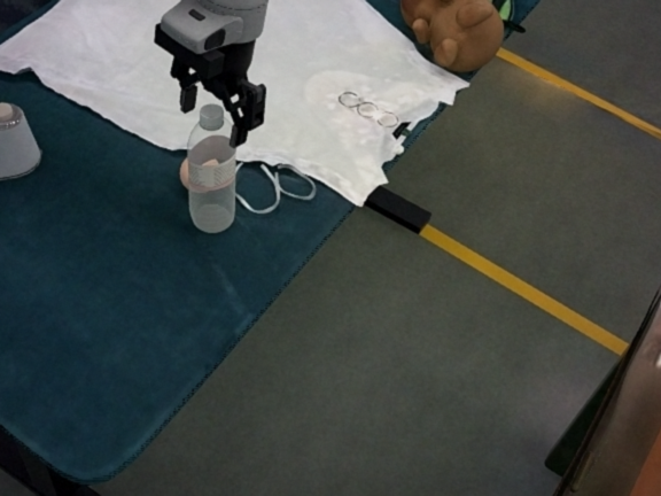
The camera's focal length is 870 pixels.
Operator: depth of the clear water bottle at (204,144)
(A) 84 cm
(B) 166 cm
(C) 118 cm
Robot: C
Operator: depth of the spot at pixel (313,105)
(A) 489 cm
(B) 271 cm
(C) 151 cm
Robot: C
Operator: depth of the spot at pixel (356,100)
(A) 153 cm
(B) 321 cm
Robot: A
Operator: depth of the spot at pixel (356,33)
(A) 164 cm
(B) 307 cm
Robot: A
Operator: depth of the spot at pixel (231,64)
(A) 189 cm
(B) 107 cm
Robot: B
